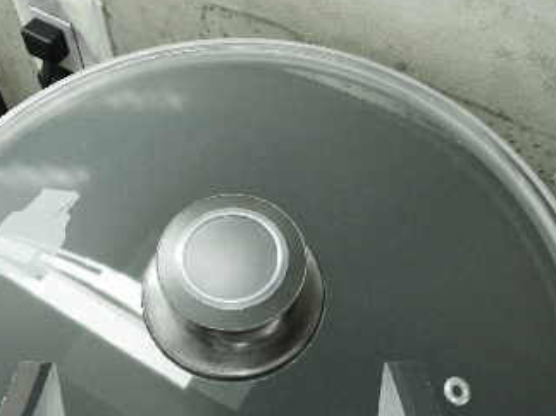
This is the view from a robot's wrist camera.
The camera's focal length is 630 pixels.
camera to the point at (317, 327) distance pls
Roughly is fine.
20 centimetres
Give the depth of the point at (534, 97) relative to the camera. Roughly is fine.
28 centimetres
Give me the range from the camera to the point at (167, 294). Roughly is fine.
18 centimetres
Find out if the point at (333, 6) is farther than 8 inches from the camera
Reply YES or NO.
YES
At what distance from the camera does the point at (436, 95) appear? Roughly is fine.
28 centimetres
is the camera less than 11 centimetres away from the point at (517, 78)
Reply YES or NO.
NO
